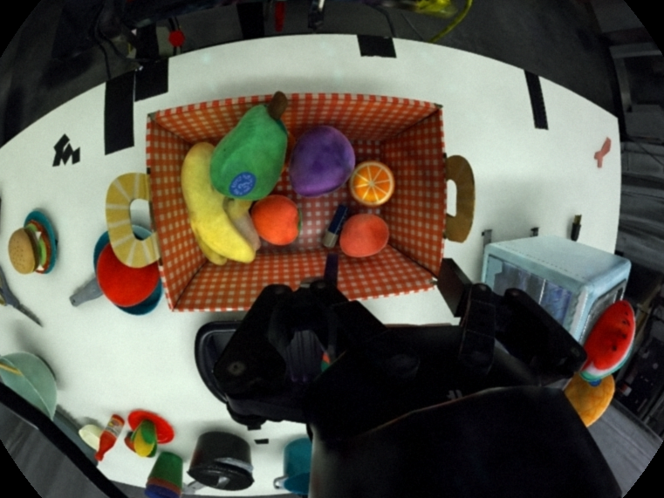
Would you say the spot at (303, 4) sits under 60 inches away from the camera?
a) Yes
b) No
-> a
Range to the spot at (235, 34)?
a) 174 inches
b) 32 inches
c) 99 inches
d) 56 inches
-> b
Where along the depth axis is the spot at (62, 242), counting from the camera?
a) 10 inches
b) 6 inches
-> a
distance from the plush watermelon slice at (612, 335) to the green plush fruit at (260, 128)?
a) 5 inches
b) 9 inches
c) 17 inches
d) 32 inches
-> c
The spot at (235, 34) from the purple plush fruit at (313, 158), distance?
a) 71 inches
b) 43 inches
-> b
Tell me: the purple plush fruit at (313, 158) or the green plush fruit at (260, 128), which is nearer the camera?
a) the green plush fruit
b) the purple plush fruit
-> a
